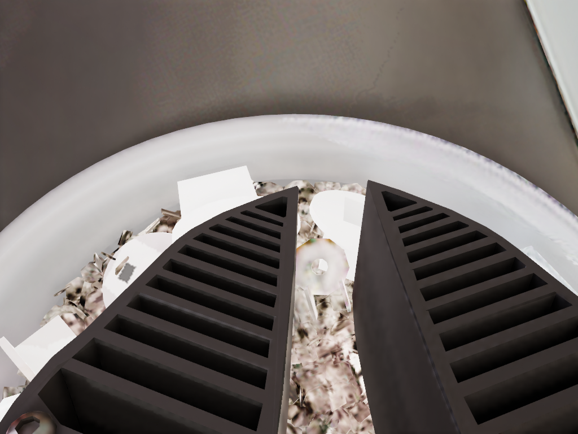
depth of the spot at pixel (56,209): 13.5 centimetres
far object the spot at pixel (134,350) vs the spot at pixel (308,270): The spot at pixel (308,270)
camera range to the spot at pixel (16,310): 15.7 centimetres
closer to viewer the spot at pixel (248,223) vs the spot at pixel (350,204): The spot at pixel (248,223)
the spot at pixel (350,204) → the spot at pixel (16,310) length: 10.7 centimetres
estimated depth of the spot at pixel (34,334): 14.4 centimetres
